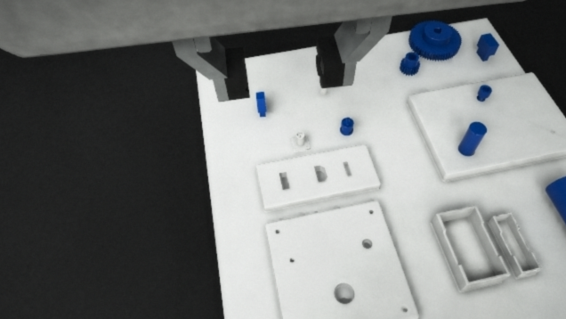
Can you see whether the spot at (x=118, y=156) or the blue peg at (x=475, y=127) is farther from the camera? The spot at (x=118, y=156)
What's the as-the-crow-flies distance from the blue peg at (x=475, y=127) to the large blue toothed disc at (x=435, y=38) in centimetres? 15.6 centimetres
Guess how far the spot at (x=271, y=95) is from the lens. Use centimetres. 49.3 centimetres
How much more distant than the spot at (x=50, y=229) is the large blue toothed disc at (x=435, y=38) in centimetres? 7.8 centimetres
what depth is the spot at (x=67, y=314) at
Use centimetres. 38.0 centimetres
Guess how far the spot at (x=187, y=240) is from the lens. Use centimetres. 41.1 centimetres
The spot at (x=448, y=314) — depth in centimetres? 35.8 centimetres
